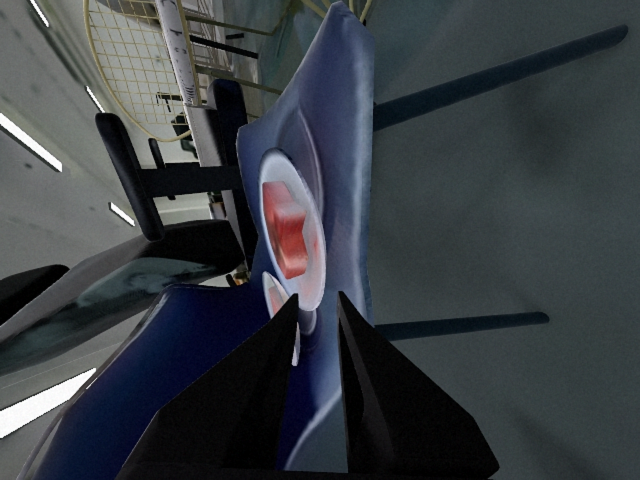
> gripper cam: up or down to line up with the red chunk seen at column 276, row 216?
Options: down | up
up
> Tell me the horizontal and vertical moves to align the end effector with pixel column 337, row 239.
1.6 cm right, 1.1 cm up.
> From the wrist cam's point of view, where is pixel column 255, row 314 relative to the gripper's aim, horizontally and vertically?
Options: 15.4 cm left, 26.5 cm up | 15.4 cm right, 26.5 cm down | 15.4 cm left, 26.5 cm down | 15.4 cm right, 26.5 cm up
15.4 cm left, 26.5 cm down
